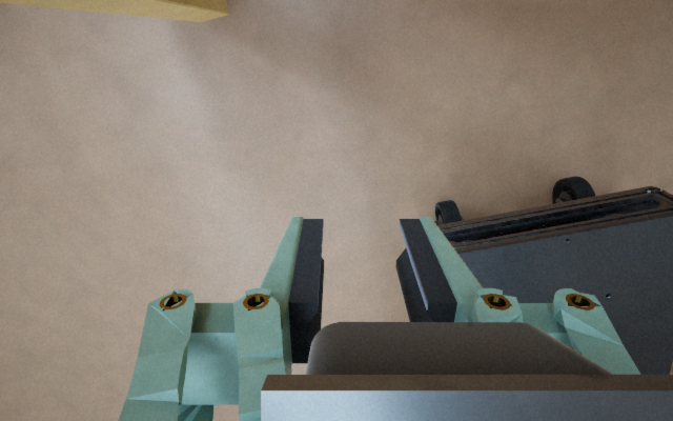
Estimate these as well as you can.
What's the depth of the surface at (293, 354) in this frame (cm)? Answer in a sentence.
It's about 10.5 cm away.
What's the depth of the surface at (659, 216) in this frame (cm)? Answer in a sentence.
It's about 76.5 cm away.
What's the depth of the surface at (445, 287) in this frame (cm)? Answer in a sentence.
It's about 10.4 cm away.
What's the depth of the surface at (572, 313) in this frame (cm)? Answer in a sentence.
It's about 8.6 cm away.
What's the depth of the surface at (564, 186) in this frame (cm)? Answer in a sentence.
It's about 108.3 cm away.
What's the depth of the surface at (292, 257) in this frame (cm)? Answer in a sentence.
It's about 11.6 cm away.
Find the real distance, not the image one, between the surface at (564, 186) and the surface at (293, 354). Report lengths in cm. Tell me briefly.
About 118.5 cm.
